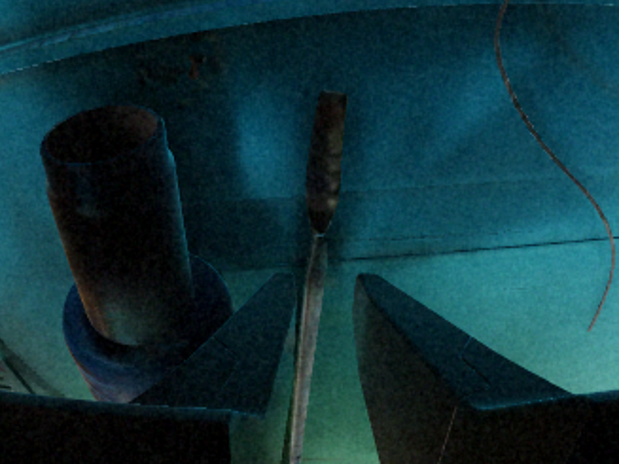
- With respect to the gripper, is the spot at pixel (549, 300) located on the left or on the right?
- Right.
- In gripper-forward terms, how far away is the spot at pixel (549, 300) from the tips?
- Roughly 0.6 cm.
